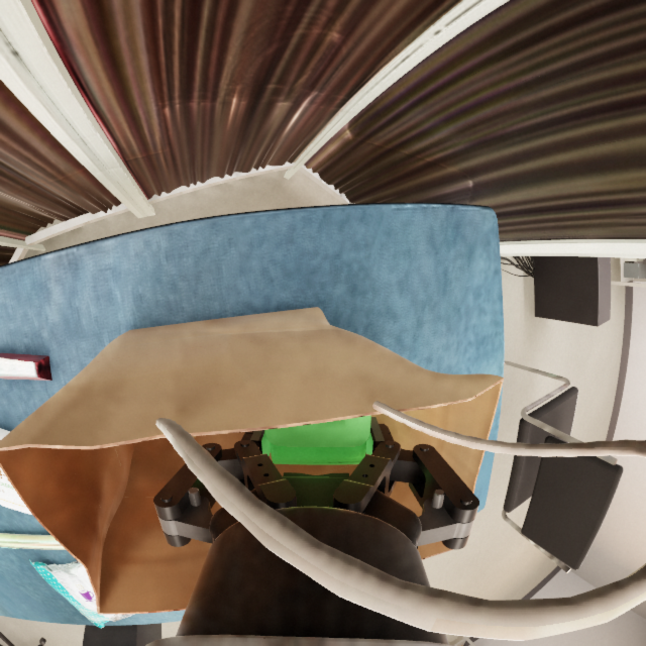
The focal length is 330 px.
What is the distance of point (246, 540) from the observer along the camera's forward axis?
0.07 m

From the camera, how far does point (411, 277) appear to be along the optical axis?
1.360 feet

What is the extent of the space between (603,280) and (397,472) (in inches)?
67.73

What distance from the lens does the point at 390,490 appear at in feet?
0.51

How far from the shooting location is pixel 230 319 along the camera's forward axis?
325 mm

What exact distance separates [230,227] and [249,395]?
0.25 m

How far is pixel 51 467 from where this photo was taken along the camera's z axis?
95mm

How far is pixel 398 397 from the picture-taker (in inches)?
5.05

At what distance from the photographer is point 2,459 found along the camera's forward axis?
2.52 inches

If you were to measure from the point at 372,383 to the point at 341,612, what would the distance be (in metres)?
0.10

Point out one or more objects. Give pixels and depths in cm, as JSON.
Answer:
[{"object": "brown paper bag", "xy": [251, 383], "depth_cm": 13.7}]

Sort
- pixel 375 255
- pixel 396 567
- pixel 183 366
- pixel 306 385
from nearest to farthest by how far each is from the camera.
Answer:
1. pixel 396 567
2. pixel 306 385
3. pixel 183 366
4. pixel 375 255

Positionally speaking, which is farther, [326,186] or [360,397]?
[326,186]

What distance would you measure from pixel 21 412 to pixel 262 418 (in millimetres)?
376

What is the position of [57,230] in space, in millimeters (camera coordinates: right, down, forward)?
(-756, -262, 691)

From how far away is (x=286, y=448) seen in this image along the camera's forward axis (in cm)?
20.0

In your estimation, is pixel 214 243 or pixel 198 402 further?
pixel 214 243

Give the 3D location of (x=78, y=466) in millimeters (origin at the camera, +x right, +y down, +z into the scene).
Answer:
(-120, 70, 118)
